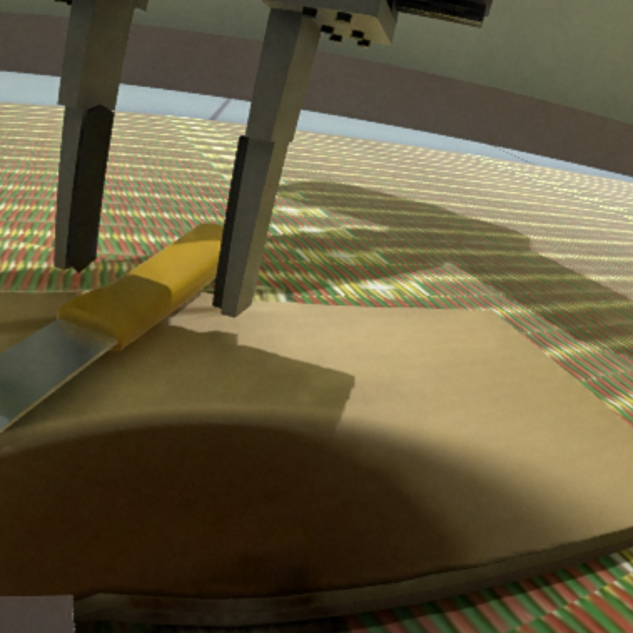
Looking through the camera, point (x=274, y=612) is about 9.1 cm away.
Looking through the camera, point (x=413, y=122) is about 105.6 cm away.
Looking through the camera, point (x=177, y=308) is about 17.7 cm away.
